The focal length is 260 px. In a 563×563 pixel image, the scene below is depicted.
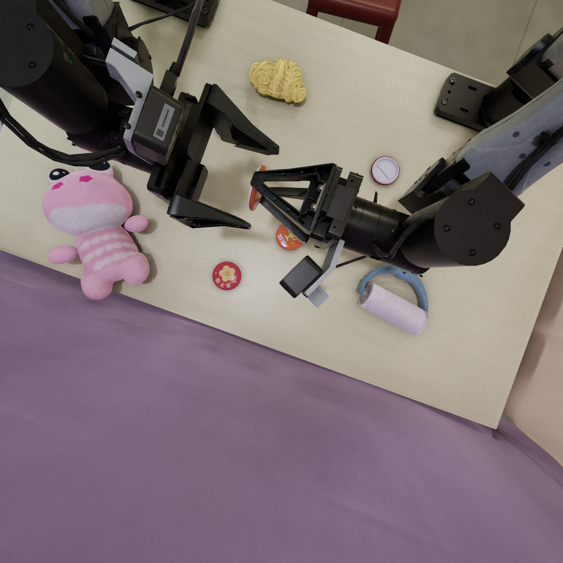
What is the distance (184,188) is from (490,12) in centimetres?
184.4

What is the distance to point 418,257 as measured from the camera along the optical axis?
22.6 centimetres

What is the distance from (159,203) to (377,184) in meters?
0.389

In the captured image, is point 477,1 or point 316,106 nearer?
point 316,106

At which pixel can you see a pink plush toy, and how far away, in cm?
(106,206), 38.9 cm

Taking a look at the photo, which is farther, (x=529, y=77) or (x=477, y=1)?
(x=477, y=1)

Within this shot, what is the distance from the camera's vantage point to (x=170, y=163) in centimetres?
25.2

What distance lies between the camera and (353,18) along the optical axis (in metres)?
0.770

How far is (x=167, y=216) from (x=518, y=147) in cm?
46.3

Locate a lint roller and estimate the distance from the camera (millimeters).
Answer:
(378,295), 414 millimeters

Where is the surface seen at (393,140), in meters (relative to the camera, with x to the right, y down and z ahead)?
(0.200, -0.252, 0.458)

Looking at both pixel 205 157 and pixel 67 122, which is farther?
pixel 205 157

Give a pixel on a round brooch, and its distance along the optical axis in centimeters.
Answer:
(230, 278), 44.7 centimeters

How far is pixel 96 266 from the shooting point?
15.59 inches

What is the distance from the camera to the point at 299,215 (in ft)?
0.807

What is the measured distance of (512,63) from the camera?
1.208 m

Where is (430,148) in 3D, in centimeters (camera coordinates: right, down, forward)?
(26.6, -23.7, 45.9)

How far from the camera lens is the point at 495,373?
462 millimetres

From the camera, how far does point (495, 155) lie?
218 millimetres

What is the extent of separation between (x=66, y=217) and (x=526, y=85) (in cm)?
67.0
